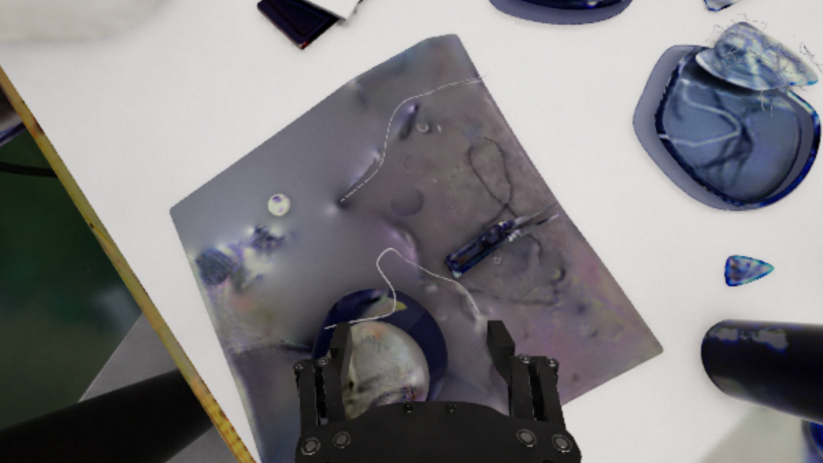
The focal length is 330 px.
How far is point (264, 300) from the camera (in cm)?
29.5
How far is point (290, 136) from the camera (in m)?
0.326
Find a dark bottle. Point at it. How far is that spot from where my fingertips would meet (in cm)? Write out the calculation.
Where the fingertips would meet: pixel (419, 336), depth: about 17.7 cm
Dark bottle: pixel (771, 373), depth: about 22.9 cm
Forward = object depth - fingertip depth = 22.9 - 17.7 = 5.2 cm
Right of the fingertips: about 24.8 cm
Down from the fingertips: about 4.3 cm
Straight-line distance = sqrt(forward^2 + right^2 + down^2) = sqrt(5.2^2 + 24.8^2 + 4.3^2) = 25.7 cm
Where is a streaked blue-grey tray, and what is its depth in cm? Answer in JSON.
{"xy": [760, 154], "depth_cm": 31.5}
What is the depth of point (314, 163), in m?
0.320
